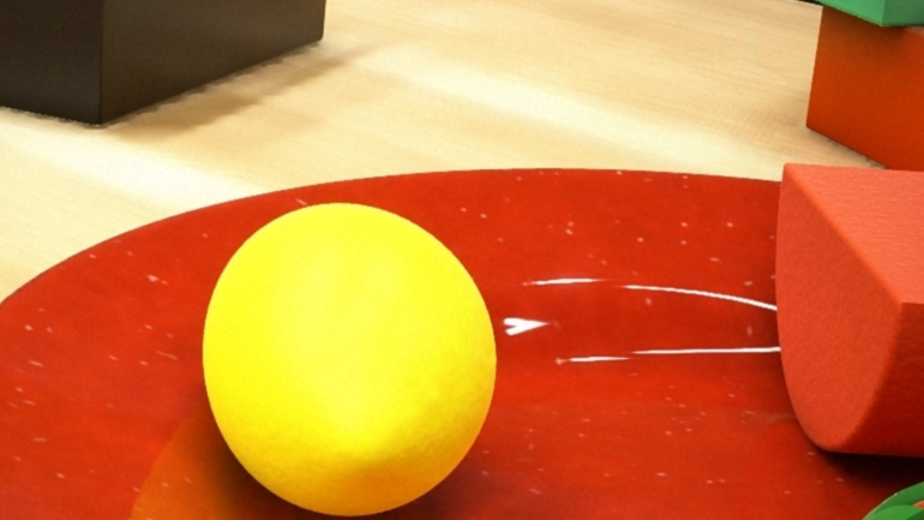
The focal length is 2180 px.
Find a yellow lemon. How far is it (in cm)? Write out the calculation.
Location: (342, 369)
Edges: (349, 204), (349, 516)
Apparent size = 516 - 204 = 312 px
Real size ~ 4.7 cm
Distance from the camera = focal length * real size / apparent size = 2180 * 4.7 / 312 = 32.8 cm
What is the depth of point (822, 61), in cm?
57.4
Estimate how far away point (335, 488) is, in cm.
31.4
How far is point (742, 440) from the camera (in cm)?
37.3
